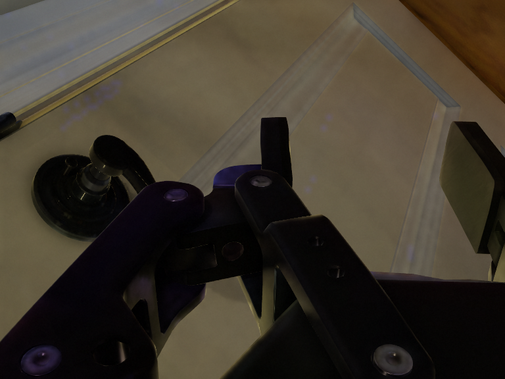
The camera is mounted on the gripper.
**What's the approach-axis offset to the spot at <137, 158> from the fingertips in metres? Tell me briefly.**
Around 0.146 m forward.

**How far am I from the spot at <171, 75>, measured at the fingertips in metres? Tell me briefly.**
0.360 m in a straight line.

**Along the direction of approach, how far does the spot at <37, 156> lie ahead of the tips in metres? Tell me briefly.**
Around 0.167 m forward.

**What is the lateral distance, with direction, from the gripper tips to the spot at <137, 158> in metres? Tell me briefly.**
Around 0.110 m to the left.

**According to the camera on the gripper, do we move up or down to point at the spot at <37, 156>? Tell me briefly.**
Down, in the image.

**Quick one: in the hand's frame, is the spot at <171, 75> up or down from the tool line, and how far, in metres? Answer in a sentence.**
It's 0.085 m down in the gripper's frame.

